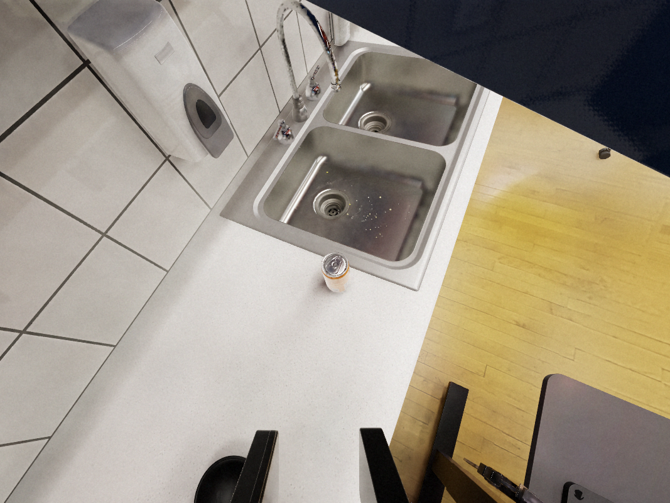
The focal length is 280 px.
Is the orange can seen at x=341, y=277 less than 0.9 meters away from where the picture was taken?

yes

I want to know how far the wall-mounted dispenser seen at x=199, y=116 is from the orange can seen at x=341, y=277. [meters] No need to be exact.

0.41 meters

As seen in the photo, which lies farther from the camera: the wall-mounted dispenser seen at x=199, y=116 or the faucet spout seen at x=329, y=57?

the faucet spout

